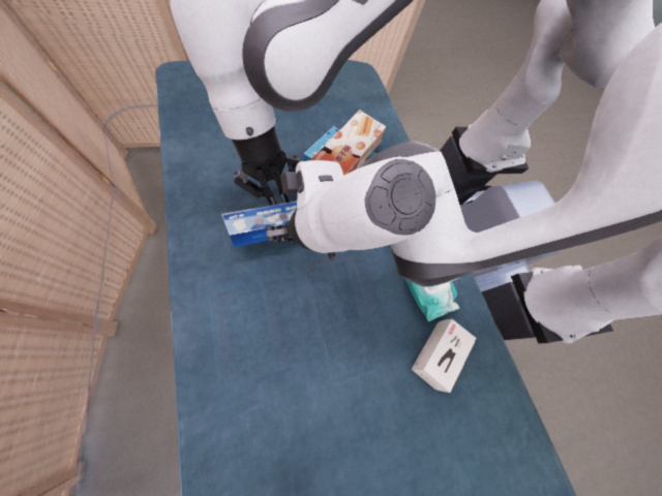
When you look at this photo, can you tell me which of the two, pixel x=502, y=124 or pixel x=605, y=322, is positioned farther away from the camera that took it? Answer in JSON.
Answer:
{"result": "pixel x=502, y=124"}
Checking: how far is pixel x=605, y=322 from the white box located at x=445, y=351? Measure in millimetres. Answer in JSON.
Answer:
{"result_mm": 350}
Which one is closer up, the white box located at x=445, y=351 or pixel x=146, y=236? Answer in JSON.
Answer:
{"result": "white box located at x=445, y=351"}
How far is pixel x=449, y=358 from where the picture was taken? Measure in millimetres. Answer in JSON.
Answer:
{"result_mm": 530}
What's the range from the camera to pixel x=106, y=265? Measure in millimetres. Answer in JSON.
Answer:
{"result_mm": 1039}
